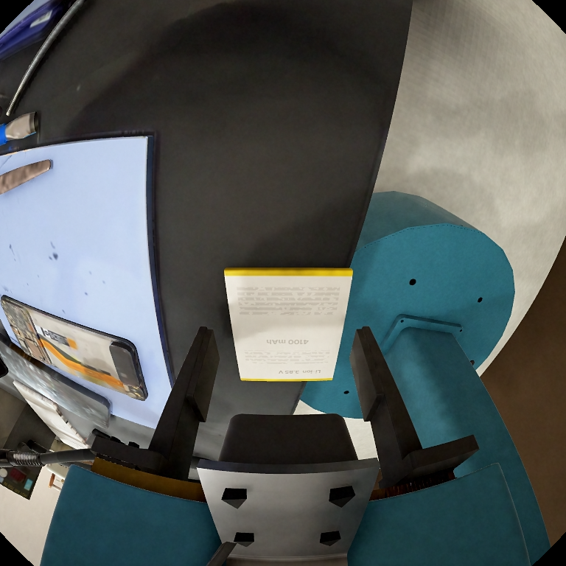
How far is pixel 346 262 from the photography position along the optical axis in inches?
4.77

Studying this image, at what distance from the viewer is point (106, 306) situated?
12.8cm

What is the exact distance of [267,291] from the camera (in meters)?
0.125

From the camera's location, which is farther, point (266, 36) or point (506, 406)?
point (506, 406)

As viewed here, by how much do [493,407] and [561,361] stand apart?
849 millimetres

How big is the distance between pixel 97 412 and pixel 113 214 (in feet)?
0.690

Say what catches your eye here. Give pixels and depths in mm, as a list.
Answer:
- mottled grey phone (26, 368): 163 mm
- white battery (284, 344): 144 mm
- blue handled brush (32, 128): 72 mm
- white slab (63, 426): 255 mm
- open phone chassis (104, 367): 155 mm

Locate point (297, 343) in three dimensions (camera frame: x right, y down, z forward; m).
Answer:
(0.008, 0.034, 0.143)

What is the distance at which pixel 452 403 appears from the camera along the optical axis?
288mm

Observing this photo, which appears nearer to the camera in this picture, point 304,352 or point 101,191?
point 101,191

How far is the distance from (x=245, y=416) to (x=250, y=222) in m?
0.084

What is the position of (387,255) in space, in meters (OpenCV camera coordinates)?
(0.159, -0.042, 0.373)

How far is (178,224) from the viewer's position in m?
0.110

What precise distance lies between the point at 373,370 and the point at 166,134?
0.434 feet

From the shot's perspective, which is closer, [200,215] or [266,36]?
[266,36]

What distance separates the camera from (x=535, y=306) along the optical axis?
2.540ft

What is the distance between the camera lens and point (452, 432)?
9.83 inches

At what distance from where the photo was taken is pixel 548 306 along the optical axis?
0.697 metres
